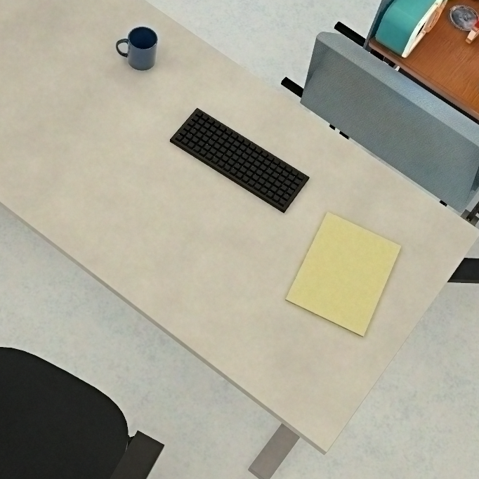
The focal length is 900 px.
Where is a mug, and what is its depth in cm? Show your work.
Pixel: (140, 38)
Opposite edges: (127, 61), (156, 33)
Apparent size = √((156 - 127)² + (61 - 33)²) = 40 px
True size ≈ 11.1 cm
Distance = focal length × true size / apparent size = 900 × 11.1 / 40 = 249.8 cm
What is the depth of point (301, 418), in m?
2.075
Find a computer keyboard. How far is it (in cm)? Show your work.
Pixel: (252, 172)
Opposite edges: (183, 124), (297, 195)
Apparent size = √((297 - 183)² + (195 - 124)²) = 134 px
True size ≈ 35.6 cm
Distance = focal length × true size / apparent size = 900 × 35.6 / 134 = 239.1 cm
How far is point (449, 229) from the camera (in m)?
2.364
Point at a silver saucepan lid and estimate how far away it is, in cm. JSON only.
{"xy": [463, 20], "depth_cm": 274.7}
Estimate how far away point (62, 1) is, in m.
2.539
